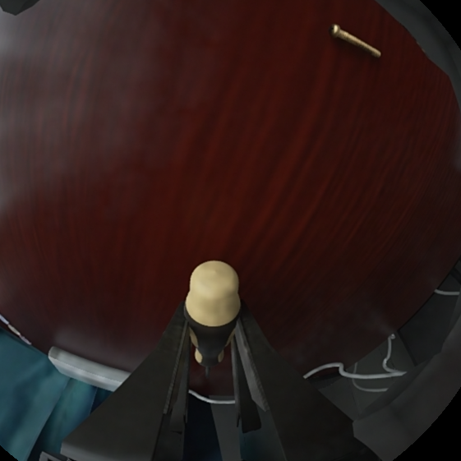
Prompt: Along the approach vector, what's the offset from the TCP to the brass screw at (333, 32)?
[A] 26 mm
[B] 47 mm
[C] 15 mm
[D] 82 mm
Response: [C]

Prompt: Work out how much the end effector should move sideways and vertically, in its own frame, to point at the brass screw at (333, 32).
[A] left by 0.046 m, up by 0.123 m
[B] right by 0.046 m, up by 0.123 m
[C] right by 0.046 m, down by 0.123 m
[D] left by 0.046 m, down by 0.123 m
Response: [B]

